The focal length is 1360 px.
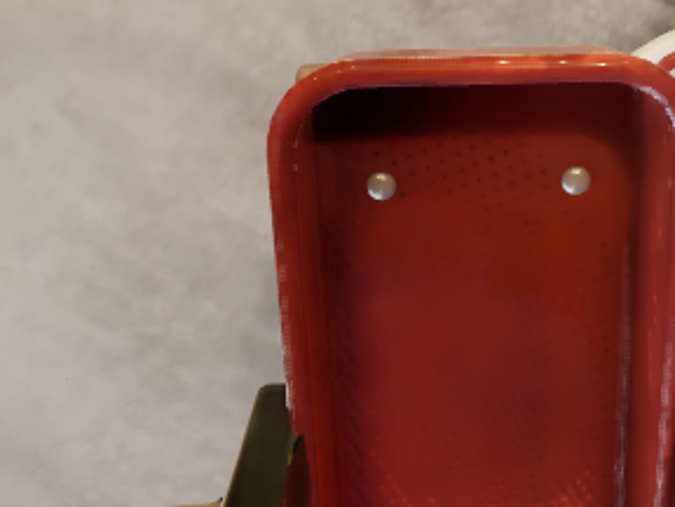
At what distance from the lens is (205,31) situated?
303 mm

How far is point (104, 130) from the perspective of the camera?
1.025 feet

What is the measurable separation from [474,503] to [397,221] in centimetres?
4.6

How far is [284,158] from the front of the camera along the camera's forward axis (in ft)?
0.514

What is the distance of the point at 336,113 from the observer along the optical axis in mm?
172

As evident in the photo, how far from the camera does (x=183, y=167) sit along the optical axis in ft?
1.032

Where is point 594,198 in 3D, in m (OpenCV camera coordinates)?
(0.033, -0.007, 0.175)

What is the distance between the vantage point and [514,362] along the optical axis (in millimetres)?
186

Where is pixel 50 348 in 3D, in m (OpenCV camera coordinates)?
(-0.068, 0.023, 0.333)

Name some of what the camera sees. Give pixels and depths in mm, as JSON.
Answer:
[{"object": "red open container", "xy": [439, 294], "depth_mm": 182}]

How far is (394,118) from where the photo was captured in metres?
0.172

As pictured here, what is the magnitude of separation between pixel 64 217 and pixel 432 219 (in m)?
0.162

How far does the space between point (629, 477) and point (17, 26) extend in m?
0.179

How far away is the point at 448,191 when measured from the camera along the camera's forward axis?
6.90 inches
